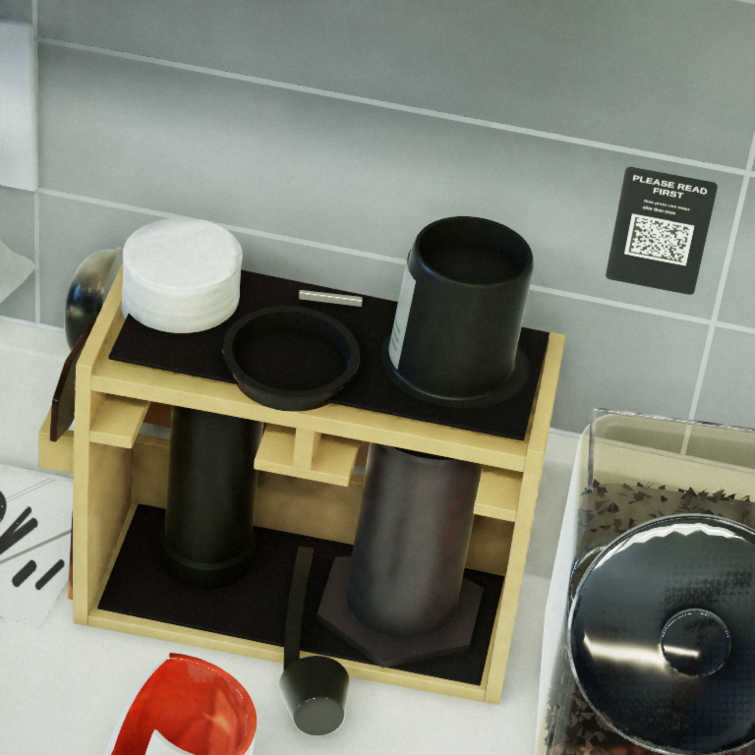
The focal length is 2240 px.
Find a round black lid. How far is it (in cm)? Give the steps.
Position in the image: (263, 395)
Edges: (224, 358), (359, 358)
Size in pixels = 359 − 224 = 135 px
Physical size ≈ 7.4 cm
Distance from the camera = focal length × physical size / size in pixels = 2240 × 7.4 / 135 = 122.8 cm
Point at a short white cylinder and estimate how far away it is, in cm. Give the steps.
Position in the image: (165, 284)
Edges: (122, 274), (240, 277)
Size in pixels = √((240 − 122)² + (277 − 274)²) = 118 px
Physical size ≈ 6.5 cm
Distance from the camera = focal length × physical size / size in pixels = 2240 × 6.5 / 118 = 123.4 cm
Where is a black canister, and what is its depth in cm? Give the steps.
Position in the image: (447, 360)
Edges: (453, 406), (462, 216)
Size in pixels = √((462 − 453)² + (406 − 216)²) = 190 px
Physical size ≈ 10.4 cm
Distance from the camera = focal length × physical size / size in pixels = 2240 × 10.4 / 190 = 122.6 cm
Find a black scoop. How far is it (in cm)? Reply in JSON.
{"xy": [321, 713], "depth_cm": 125.9}
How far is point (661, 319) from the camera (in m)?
1.293
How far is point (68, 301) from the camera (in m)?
1.307
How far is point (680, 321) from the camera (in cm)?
129.1
